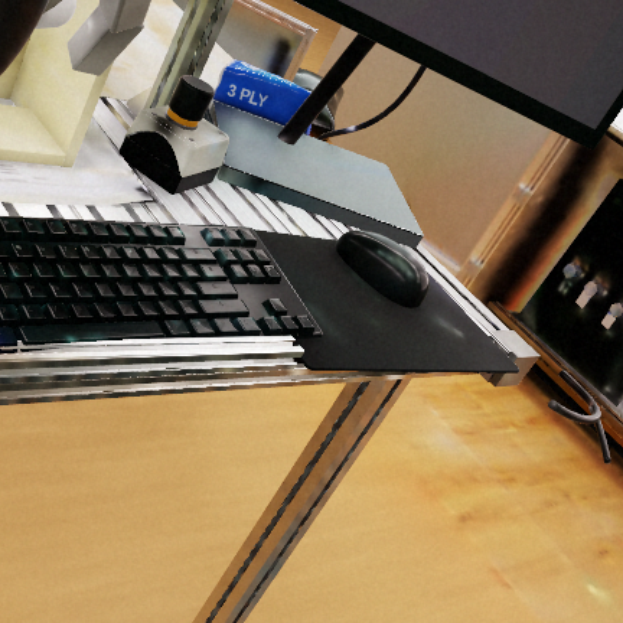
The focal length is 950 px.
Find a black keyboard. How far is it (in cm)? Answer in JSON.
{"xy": [85, 271], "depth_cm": 66.7}
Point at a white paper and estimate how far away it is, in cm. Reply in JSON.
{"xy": [103, 180], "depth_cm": 83.7}
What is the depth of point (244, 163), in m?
0.973
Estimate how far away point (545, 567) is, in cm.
198.3
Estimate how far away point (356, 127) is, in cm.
111.8
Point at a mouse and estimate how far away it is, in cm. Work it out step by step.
Location: (398, 281)
Edge pixels: (340, 236), (426, 293)
Apparent span = √((426 - 340)² + (293 - 236)²) = 103 px
True span ≈ 10.0 cm
Depth = focal length · true span / apparent span = 950 · 10.0 / 103 = 92.2 cm
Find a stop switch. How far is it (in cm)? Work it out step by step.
Location: (191, 157)
Edge pixels: (151, 181), (214, 92)
Apparent span = √((214 - 151)² + (181 - 92)²) = 109 px
True span ≈ 10.0 cm
Depth = focal length · true span / apparent span = 950 · 10.0 / 109 = 87.2 cm
